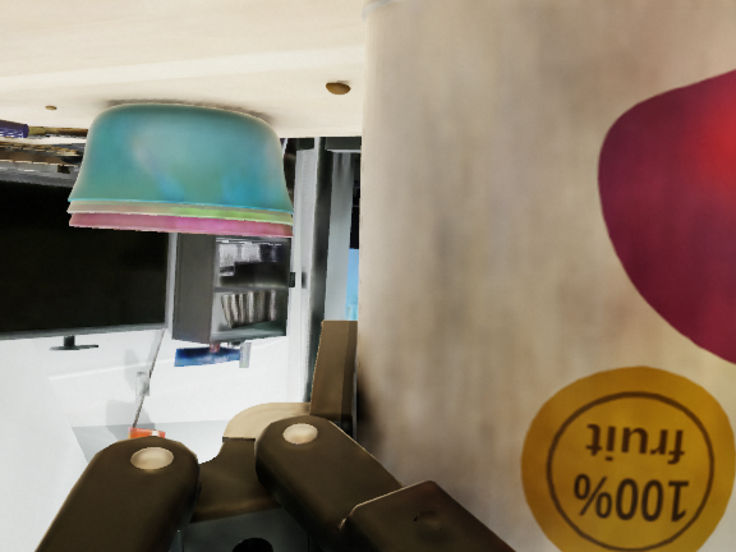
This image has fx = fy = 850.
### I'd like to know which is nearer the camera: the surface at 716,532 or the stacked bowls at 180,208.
the surface at 716,532

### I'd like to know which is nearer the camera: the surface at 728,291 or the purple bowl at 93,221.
the surface at 728,291

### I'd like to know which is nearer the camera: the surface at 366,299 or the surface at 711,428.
the surface at 711,428

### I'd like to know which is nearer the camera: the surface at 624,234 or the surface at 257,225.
the surface at 624,234

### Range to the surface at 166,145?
41.5 centimetres

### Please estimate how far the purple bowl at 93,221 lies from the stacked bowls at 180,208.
4.6 centimetres

